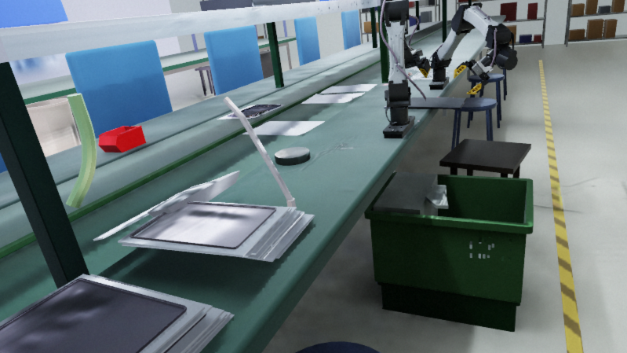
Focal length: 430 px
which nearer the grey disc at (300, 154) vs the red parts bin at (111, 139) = The grey disc.
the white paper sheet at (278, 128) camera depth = 1.78 m.
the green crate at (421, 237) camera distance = 1.51 m.
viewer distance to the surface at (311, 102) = 2.20 m.
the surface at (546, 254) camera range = 1.93 m.
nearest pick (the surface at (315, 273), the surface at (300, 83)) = The surface at (315, 273).
